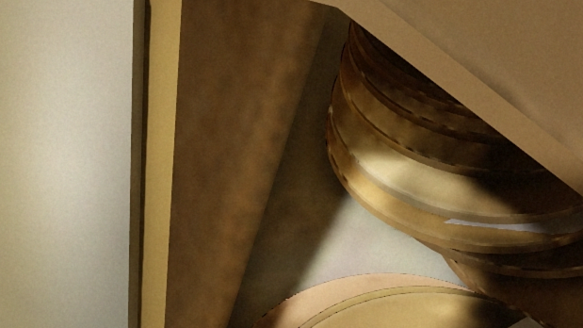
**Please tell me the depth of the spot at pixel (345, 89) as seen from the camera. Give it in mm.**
Depth: 206 mm.

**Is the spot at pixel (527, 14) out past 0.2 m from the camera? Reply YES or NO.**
NO

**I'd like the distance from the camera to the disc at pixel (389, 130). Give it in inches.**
Approximately 7.8 in.

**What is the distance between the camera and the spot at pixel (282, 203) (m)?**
Looks like 0.201 m.

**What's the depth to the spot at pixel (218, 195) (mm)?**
Roughly 134 mm.

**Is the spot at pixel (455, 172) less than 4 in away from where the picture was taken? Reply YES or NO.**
NO

